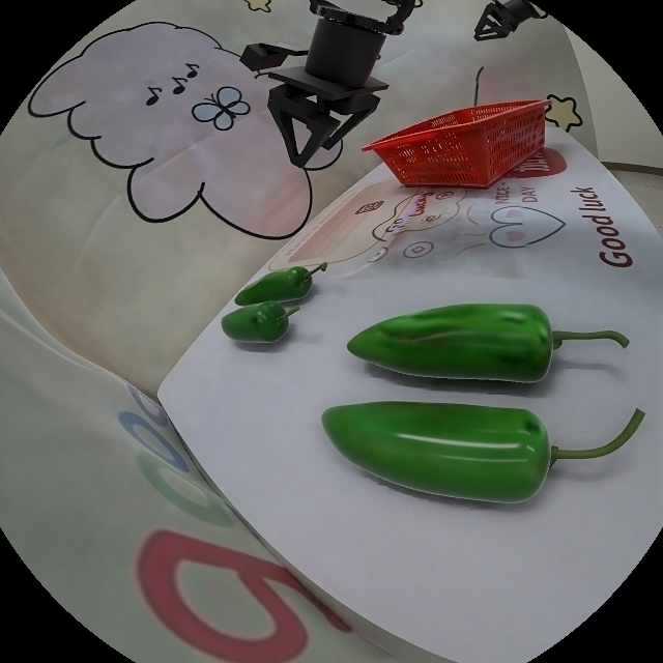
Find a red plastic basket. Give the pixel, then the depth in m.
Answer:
[472,143], 0.234 m

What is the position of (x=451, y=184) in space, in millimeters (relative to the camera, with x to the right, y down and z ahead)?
(184, -226, 337)

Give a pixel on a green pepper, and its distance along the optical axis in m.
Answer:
(468, 441), 0.081 m

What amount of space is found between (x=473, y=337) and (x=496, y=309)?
2.2 centimetres

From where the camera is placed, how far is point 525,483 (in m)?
0.065

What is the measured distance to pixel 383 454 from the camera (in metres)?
0.100

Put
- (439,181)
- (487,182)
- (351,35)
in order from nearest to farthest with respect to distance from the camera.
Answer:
(351,35), (487,182), (439,181)

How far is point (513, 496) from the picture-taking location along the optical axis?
69 mm

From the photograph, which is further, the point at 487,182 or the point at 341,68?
the point at 487,182

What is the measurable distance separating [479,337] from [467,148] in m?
0.284

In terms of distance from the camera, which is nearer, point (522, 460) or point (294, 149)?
point (522, 460)

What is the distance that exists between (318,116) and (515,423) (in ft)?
0.789

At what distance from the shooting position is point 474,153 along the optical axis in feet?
0.808

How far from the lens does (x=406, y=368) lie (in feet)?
0.476

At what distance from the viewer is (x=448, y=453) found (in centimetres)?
8.3

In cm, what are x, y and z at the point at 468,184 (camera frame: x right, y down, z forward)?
(19.7, -21.0, 30.5)

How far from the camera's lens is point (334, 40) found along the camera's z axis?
0.363ft

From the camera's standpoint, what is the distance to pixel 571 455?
64 mm

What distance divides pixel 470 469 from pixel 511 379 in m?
0.060
